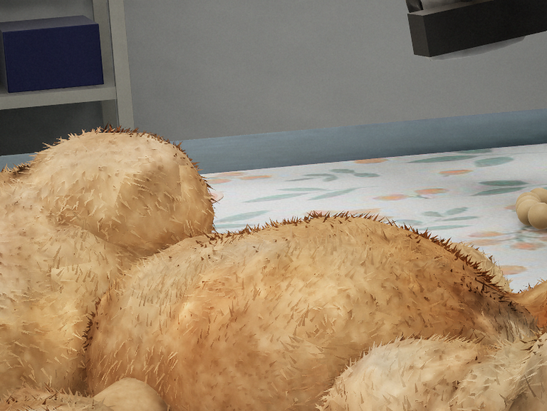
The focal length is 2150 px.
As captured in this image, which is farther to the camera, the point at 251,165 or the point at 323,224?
the point at 251,165

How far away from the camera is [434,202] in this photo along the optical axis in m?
1.289

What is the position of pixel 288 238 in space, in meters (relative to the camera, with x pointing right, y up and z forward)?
(0.005, -0.011, 0.701)

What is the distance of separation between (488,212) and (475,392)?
0.648 m

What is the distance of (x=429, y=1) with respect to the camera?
4.225 ft

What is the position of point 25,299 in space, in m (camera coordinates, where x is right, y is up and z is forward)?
(-0.085, -0.032, 0.734)

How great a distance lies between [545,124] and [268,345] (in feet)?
3.246

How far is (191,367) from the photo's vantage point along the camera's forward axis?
682mm

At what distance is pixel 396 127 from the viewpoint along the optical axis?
168.0 cm

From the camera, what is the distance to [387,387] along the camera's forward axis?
618 millimetres

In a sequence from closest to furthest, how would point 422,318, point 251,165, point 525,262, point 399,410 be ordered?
point 399,410
point 422,318
point 525,262
point 251,165

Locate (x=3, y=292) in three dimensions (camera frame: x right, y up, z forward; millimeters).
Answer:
(-92, -30, 734)

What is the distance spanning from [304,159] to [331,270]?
86.0cm

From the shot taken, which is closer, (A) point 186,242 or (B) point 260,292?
(B) point 260,292

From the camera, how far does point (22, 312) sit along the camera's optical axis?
2.400 feet

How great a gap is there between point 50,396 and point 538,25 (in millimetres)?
693

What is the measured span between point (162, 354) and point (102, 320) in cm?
3.6

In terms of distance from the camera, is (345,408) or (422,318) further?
(422,318)

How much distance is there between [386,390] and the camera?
61.7 centimetres

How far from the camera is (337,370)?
2.129 ft

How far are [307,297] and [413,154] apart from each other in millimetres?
857

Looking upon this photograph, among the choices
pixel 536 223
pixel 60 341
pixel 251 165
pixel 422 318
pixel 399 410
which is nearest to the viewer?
pixel 399 410

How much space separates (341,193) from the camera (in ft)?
4.441
